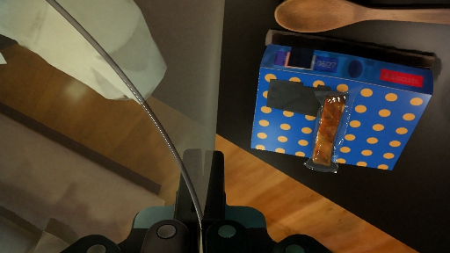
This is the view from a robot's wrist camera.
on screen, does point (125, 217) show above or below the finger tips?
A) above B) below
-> B) below
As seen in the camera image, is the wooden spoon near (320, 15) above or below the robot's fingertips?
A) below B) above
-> B) above
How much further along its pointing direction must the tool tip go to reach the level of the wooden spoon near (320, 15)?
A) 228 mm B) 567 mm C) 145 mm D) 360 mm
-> D) 360 mm
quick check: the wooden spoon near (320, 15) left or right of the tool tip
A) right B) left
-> A) right
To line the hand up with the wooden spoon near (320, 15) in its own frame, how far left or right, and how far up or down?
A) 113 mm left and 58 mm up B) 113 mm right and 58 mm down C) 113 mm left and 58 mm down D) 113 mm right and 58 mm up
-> B) 113 mm right and 58 mm down
